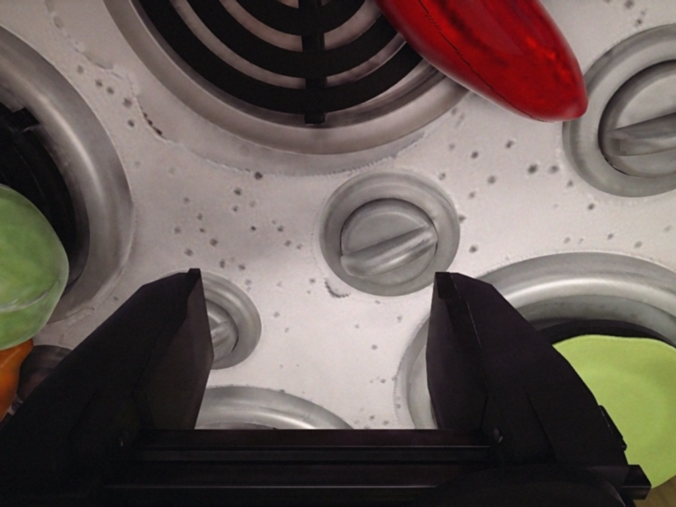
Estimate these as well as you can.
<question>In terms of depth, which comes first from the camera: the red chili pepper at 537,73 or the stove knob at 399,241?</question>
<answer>the red chili pepper</answer>
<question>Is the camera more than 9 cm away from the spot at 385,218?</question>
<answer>yes</answer>
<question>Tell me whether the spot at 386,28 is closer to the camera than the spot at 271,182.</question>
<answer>yes</answer>
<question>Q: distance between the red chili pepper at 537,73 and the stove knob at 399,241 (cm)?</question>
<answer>7.2 cm</answer>
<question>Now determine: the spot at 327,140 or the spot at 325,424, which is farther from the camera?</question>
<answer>the spot at 325,424</answer>
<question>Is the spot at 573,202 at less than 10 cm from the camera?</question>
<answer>no</answer>
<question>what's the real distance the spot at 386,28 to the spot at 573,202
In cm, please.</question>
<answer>9.3 cm</answer>
